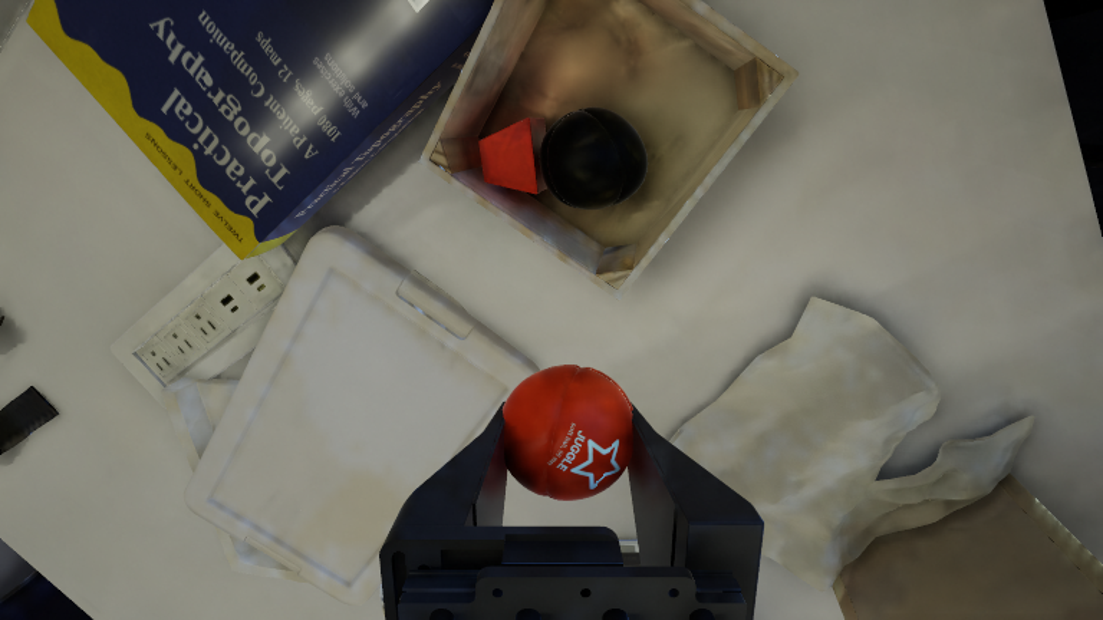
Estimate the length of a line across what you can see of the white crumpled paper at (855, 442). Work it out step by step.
Actual size ≈ 16.8 cm
Opposite edges: (765, 351), (934, 522)
Size in the image = √((934 − 765)² + (522 − 351)²) = 240 px
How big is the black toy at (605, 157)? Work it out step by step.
Actual size ≈ 5.8 cm
Opposite edges: (540, 157), (647, 157)
Size in the image = 647 − 540 = 107 px
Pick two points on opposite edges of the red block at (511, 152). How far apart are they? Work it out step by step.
Actual size ≈ 3.4 cm
Opposite edges: (511, 125), (513, 189)
Size in the image = √((513 − 511)² + (189 − 125)²) = 64 px
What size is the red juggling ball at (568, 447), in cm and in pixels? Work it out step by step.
Actual size ≈ 5.1 cm
Opposite edges: (568, 364), (568, 500)
Size in the image = 500 − 364 = 136 px
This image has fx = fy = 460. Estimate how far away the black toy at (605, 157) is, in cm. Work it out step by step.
Distance = focal length × actual size / size in the image = 460 × 5.8 / 107 = 24.9 cm
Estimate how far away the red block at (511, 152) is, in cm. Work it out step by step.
Distance = focal length × actual size / size in the image = 460 × 3.4 / 64 = 24.4 cm
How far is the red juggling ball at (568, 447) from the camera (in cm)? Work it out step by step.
Distance = focal length × actual size / size in the image = 460 × 5.1 / 136 = 17.2 cm
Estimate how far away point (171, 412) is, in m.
0.416
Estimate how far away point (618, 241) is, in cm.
30.1
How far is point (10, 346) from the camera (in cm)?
46.8
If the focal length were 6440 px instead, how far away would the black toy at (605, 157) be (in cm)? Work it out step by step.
Distance = focal length × actual size / size in the image = 6440 × 5.8 / 107 = 349.1 cm
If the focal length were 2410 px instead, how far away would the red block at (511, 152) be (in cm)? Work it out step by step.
Distance = focal length × actual size / size in the image = 2410 × 3.4 / 64 = 128.0 cm
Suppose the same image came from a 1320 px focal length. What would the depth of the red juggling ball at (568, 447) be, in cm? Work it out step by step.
Distance = focal length × actual size / size in the image = 1320 × 5.1 / 136 = 49.5 cm
